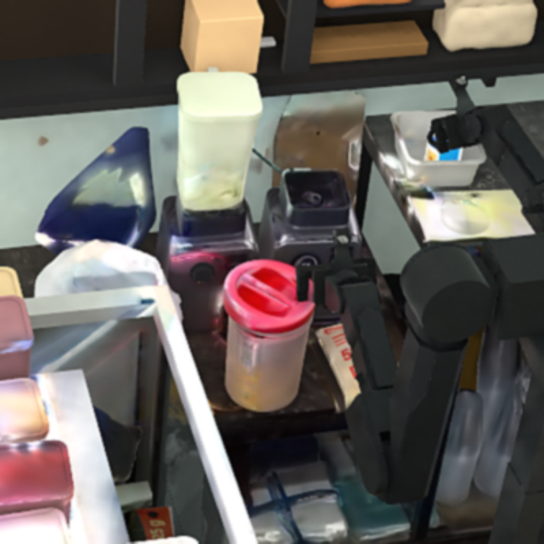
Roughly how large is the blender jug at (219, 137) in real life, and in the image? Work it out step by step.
Actual size ≈ 25.4 cm
Edges: (219, 72), (219, 209)
Size in pixels = 209 − 72 = 137 px
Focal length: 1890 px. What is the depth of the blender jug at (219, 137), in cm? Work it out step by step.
Distance = focal length × actual size ÷ size in pixels = 1890 × 25.4 ÷ 137 = 350.4 cm
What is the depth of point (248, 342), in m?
3.363
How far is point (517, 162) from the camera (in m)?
3.445
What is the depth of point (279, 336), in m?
3.340
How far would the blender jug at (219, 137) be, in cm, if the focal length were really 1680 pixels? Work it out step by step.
Distance = focal length × actual size ÷ size in pixels = 1680 × 25.4 ÷ 137 = 311.5 cm
